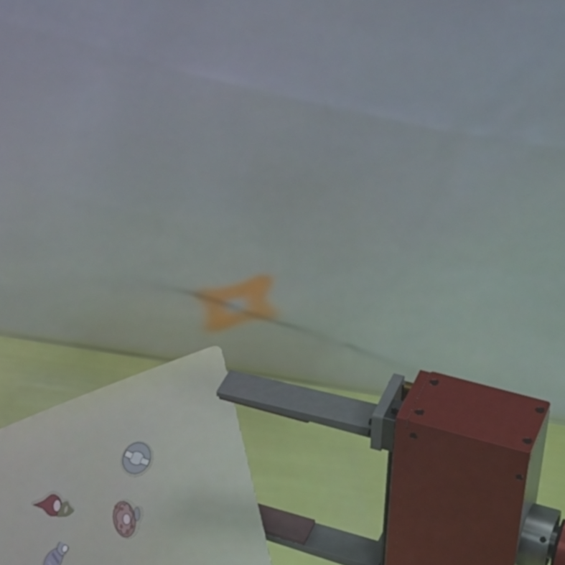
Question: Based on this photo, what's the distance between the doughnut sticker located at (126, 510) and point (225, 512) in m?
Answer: 0.066

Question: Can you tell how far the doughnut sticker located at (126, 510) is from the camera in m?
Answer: 1.095

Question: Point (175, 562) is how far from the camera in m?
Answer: 1.063

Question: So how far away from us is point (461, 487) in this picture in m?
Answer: 0.968

